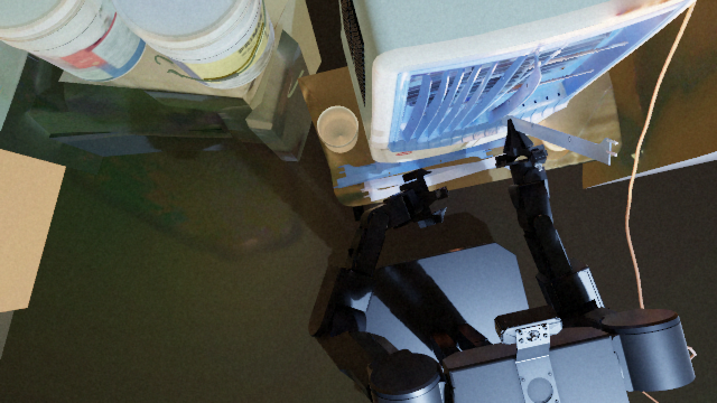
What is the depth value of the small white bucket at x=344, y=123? Roughly 164 centimetres
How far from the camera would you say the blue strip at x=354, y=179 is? Roughly 162 centimetres
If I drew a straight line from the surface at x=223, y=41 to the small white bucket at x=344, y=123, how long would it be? Roughly 52 centimetres
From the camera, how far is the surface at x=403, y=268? Roughly 195 centimetres
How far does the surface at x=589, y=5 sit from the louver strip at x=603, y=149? Roughly 21 centimetres
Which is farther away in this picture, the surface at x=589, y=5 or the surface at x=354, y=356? The surface at x=354, y=356
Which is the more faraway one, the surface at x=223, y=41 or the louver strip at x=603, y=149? The surface at x=223, y=41
